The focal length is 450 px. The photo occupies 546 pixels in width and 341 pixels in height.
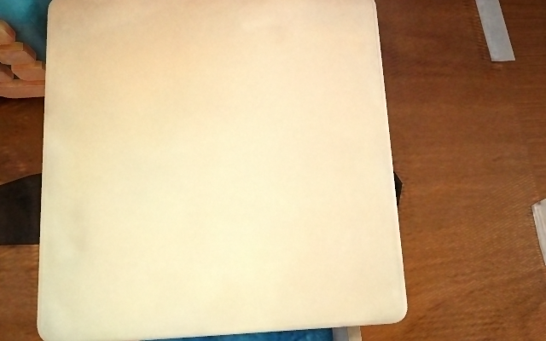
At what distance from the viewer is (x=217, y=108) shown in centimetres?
19.6

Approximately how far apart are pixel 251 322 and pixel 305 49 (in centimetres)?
12.0

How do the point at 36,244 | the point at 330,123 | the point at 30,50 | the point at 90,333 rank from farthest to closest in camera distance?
the point at 36,244 → the point at 30,50 → the point at 330,123 → the point at 90,333

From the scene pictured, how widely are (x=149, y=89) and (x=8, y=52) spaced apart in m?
0.083

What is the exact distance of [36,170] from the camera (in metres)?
0.286

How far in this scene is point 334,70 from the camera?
0.665ft

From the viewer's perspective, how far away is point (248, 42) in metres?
0.203

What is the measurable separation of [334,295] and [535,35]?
10.36 inches

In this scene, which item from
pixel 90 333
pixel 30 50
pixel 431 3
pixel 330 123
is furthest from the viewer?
pixel 431 3

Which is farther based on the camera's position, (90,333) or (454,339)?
(454,339)

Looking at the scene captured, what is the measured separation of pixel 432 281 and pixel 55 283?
21.9 cm

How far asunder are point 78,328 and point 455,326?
0.731 ft

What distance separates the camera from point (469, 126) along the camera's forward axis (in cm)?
31.0

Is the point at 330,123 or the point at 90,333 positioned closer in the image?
the point at 90,333

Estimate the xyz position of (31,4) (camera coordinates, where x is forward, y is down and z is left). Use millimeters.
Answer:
(202, -74, 108)

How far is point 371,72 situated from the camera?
20.4 cm

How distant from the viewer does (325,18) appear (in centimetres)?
20.7

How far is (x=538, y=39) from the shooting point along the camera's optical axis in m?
0.326

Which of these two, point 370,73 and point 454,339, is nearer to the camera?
point 370,73

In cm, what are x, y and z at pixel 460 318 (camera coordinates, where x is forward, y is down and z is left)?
(28.6, 9.4, -11.8)

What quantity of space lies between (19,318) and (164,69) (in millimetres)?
182

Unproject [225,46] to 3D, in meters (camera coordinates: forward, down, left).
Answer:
(0.201, -0.055, 0.021)

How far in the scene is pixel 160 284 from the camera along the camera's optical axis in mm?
181
